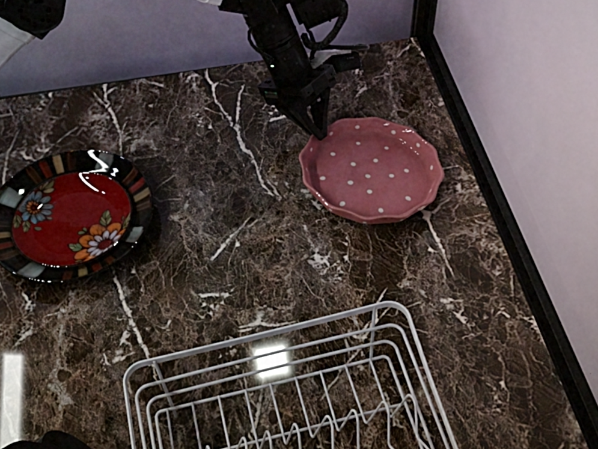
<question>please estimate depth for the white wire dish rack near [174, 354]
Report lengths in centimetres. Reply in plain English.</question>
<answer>That's 78.8 centimetres.</answer>
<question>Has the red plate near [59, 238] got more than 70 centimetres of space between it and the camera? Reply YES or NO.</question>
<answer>YES.</answer>
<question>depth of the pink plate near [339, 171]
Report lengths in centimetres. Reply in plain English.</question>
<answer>The depth is 105.6 centimetres.</answer>
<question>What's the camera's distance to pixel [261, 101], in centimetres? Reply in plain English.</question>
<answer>The camera is 117.0 centimetres from pixel [261, 101].</answer>
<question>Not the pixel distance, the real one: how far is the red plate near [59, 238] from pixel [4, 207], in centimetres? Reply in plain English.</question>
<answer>Around 9.7 centimetres.</answer>
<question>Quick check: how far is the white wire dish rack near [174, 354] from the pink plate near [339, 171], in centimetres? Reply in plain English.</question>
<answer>38.7 centimetres or so.</answer>
